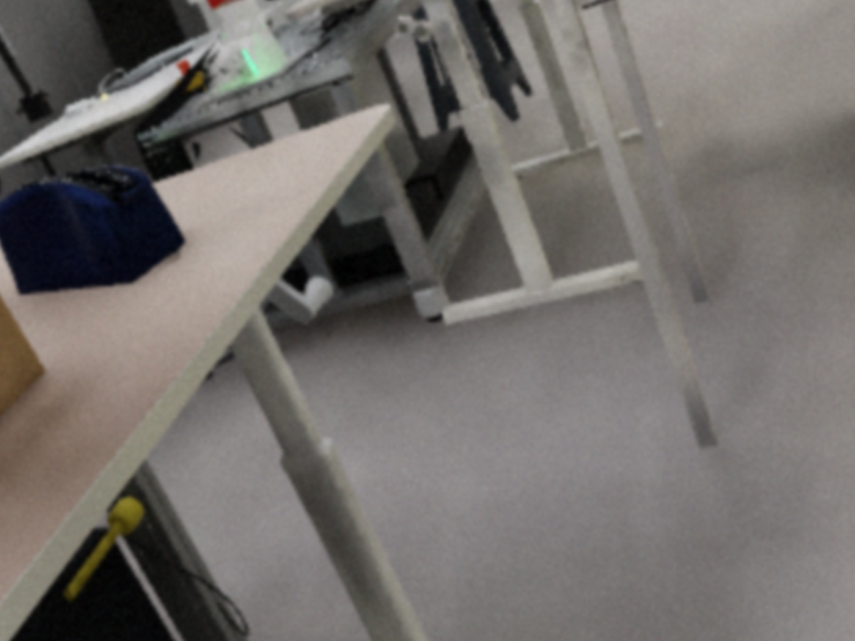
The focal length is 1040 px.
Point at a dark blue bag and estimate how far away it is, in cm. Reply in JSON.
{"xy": [67, 243], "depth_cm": 96.6}
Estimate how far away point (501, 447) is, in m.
2.09
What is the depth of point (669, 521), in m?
1.69
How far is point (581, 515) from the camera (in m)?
1.80
